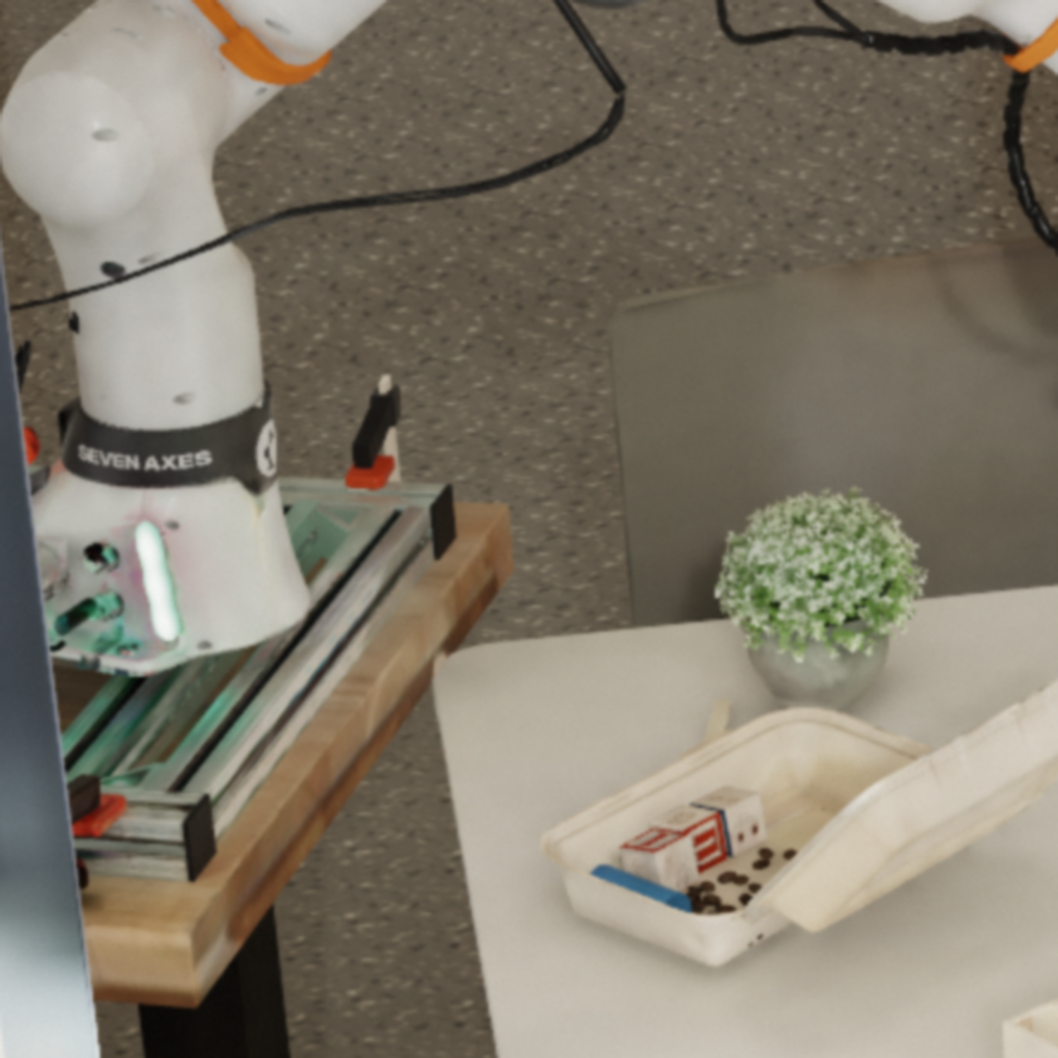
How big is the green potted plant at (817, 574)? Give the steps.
Real size ≈ 12.5 cm
Opposite edges: (777, 501), (875, 678)
Size in the image = √((875 - 777)² + (678 - 501)²) = 202 px
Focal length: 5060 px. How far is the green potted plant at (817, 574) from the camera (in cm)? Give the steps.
Depth = focal length × real size / size in the image = 5060 × 12.5 / 202 = 313.1 cm
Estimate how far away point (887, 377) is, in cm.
367.0
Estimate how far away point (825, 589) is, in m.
3.050
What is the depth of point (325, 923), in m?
4.484
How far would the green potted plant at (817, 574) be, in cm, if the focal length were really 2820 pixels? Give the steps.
Depth = focal length × real size / size in the image = 2820 × 12.5 / 202 = 174.5 cm
